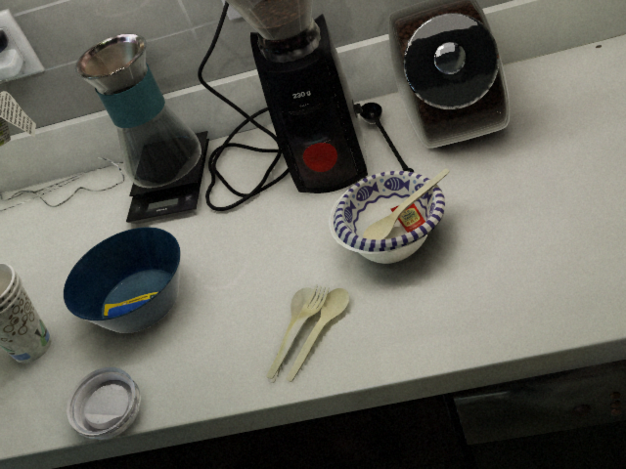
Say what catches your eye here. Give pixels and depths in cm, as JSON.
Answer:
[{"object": "cream disposable spoon", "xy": [334, 303], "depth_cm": 114.2}, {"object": "black coffee grinder", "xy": [282, 59], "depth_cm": 120.2}, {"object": "cream plastic fork", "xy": [288, 346], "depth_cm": 110.0}, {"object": "blue bowl", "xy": [148, 247], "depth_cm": 128.1}, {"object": "black scale", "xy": [164, 205], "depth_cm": 138.1}]

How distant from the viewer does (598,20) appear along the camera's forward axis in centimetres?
136.0

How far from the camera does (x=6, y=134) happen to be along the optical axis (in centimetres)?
138.5

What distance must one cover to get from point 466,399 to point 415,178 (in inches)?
12.43

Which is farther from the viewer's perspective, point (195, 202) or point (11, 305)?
point (195, 202)

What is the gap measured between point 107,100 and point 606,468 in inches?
34.62

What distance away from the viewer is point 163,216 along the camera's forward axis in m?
1.372

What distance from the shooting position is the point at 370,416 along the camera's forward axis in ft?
3.522

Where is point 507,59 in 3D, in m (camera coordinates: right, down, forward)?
(0.314, -0.284, 1.405)

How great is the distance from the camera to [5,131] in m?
1.383

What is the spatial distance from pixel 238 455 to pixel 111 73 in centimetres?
57.4

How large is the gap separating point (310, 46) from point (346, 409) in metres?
0.495

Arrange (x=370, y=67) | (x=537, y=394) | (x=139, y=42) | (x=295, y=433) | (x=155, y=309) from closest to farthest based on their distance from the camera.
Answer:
(x=537, y=394), (x=295, y=433), (x=155, y=309), (x=139, y=42), (x=370, y=67)

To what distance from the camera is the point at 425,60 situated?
1.190 m

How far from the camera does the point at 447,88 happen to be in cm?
119.0

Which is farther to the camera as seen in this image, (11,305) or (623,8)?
(623,8)

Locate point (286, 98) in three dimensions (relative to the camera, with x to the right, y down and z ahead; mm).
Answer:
(-38, -190, 1214)

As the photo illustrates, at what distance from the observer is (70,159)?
1.528 m
